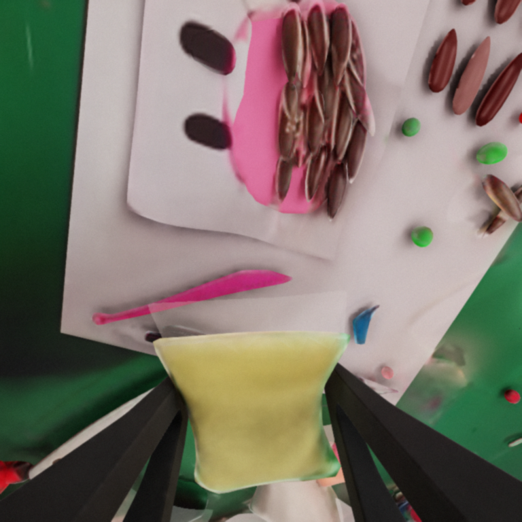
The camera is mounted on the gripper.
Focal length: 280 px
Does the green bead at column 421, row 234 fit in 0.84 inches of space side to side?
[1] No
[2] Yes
2
